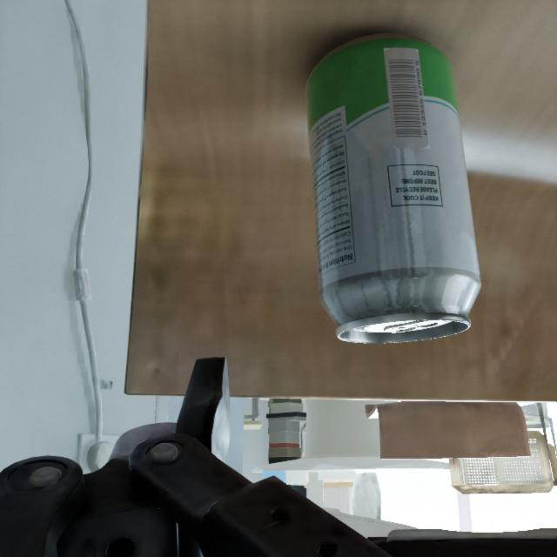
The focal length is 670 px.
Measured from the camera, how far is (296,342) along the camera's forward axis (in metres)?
0.448

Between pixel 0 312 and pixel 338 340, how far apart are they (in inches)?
15.99

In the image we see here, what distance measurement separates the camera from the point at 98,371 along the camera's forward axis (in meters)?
0.770

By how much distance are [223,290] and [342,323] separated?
19.3cm

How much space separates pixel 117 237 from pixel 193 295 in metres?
0.413

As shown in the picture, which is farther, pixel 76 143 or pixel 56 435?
pixel 76 143

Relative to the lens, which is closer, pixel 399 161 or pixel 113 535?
pixel 113 535

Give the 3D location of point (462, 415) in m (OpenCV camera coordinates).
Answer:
(0.435, 0.324, 1.580)

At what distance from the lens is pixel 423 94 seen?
266 millimetres

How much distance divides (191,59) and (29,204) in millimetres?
513

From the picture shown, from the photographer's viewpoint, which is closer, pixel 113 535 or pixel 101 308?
pixel 113 535

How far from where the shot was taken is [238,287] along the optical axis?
451mm

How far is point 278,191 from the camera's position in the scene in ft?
1.416

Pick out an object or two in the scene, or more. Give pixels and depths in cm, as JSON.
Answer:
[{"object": "green white can", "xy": [404, 271], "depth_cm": 24.6}]

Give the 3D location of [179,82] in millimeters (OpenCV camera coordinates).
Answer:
(-45, -89, 303)

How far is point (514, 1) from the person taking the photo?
26.0cm

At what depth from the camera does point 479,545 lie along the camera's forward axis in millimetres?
93

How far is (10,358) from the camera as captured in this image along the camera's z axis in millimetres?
692
